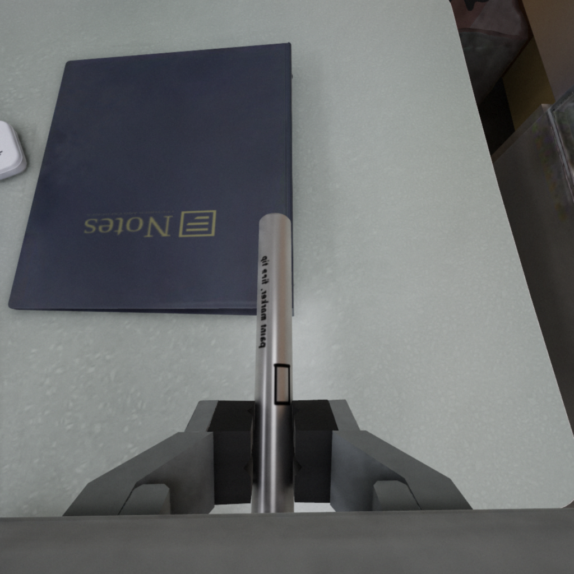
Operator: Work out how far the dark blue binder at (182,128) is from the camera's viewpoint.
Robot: Roughly 329 mm.
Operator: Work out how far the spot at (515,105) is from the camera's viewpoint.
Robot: Roughly 1277 mm.
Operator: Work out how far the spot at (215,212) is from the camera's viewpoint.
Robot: Roughly 299 mm.
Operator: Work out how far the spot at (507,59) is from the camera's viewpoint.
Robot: Roughly 956 mm.
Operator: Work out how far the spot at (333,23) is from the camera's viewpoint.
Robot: Roughly 408 mm.
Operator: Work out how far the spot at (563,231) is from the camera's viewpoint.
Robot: Roughly 412 mm.
